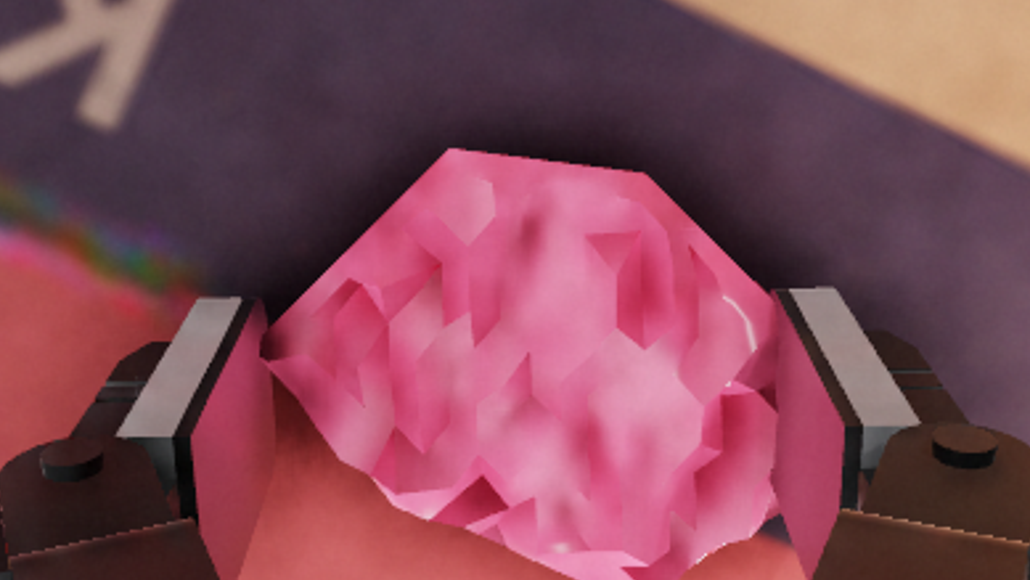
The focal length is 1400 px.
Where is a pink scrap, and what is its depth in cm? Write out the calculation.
Position in the image: (517, 387)
Opposite edges: (386, 210), (721, 545)
Apparent size = sqrt((721 - 386)**2 + (545 - 210)**2) = 474 px
Actual size ~ 5.4 cm
Distance from the camera = focal length * actual size / apparent size = 1400 * 5.4 / 474 = 15.9 cm
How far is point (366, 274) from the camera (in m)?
0.143
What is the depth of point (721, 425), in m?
0.156
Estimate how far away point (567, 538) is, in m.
0.156
